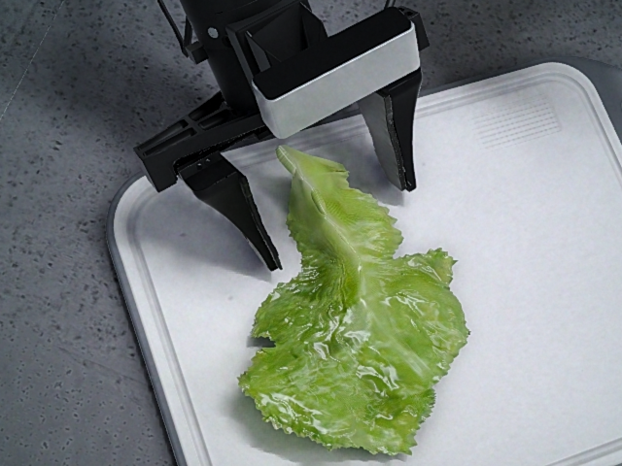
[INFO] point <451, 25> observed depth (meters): 0.679
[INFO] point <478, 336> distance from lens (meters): 0.608
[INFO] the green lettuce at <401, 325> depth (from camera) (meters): 0.594
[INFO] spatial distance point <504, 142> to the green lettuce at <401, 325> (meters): 0.131
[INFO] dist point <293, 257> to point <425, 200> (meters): 0.083
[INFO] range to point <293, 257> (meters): 0.610
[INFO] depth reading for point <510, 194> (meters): 0.638
